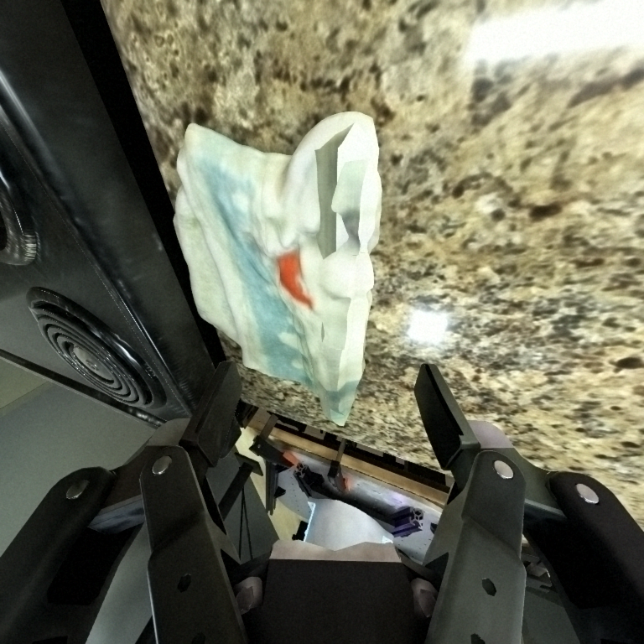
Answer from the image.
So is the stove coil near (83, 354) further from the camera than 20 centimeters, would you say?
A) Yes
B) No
A
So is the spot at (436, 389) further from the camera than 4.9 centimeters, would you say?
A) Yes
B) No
A
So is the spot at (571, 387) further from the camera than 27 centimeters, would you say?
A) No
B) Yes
A
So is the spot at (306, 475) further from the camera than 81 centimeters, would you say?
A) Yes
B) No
B
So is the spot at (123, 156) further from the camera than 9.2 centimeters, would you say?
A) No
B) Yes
B
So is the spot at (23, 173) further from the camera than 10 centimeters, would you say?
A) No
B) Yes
B
